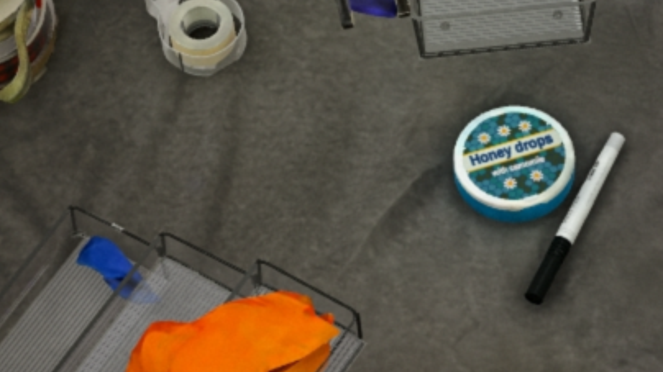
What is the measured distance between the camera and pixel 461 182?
178.7cm

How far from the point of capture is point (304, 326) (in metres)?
1.622

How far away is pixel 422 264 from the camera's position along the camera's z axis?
1781mm

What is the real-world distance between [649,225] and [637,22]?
0.159 m

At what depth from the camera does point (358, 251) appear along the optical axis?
1786mm

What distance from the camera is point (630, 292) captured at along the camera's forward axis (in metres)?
1.760

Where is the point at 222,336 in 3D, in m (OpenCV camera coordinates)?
(-0.063, 0.087, 1.615)

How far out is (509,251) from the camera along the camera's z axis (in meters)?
1.781

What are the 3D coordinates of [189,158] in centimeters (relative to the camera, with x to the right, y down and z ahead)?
(-9.3, -1.8, 183.6)

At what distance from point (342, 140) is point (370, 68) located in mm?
60

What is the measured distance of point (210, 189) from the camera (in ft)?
5.944

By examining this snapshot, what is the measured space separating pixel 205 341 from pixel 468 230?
0.804ft

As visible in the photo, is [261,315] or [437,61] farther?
[437,61]

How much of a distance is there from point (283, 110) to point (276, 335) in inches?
10.74

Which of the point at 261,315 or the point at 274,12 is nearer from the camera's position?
the point at 261,315

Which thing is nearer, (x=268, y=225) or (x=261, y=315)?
(x=261, y=315)

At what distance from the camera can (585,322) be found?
175.1cm

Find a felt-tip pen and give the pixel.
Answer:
(578, 205)
